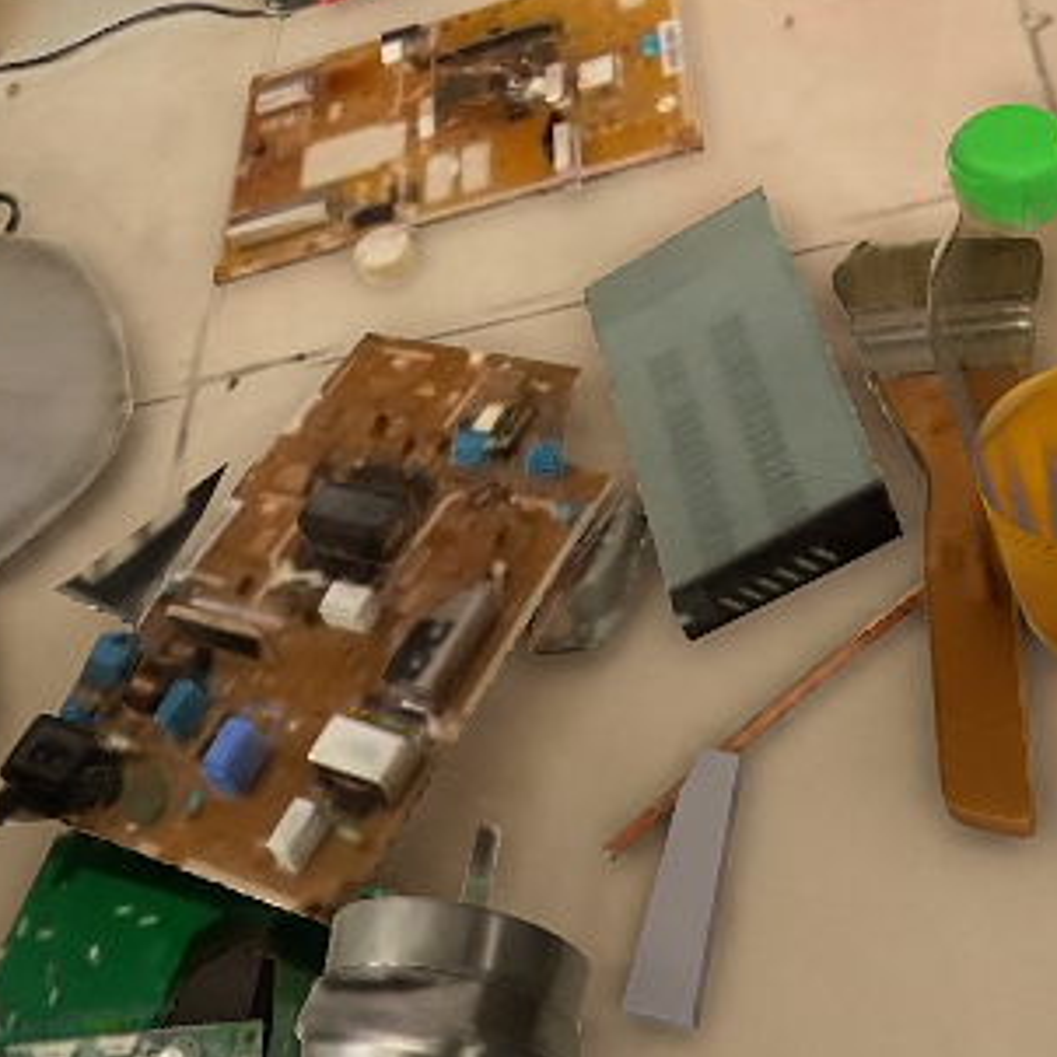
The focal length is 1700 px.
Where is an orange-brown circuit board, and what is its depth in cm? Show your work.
Pixel: (505, 134)
Edge pixels: (231, 182), (688, 49)
Size in the image = √((688 − 231)² + (182 − 49)²) = 476 px
Physical size ≈ 24.3 cm
Depth = focal length × physical size ÷ size in the image = 1700 × 24.3 ÷ 476 = 86.8 cm
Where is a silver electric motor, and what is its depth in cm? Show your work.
Pixel: (428, 1037)
Edge pixels: (297, 1016), (581, 1016)
Size in the image = 581 − 297 = 284 px
Physical size ≈ 7.9 cm
Depth = focal length × physical size ÷ size in the image = 1700 × 7.9 ÷ 284 = 47.3 cm
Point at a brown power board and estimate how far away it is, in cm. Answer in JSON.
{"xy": [351, 533], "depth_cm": 62.1}
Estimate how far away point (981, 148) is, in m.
0.421
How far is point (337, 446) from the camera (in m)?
0.688
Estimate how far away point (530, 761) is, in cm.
58.9
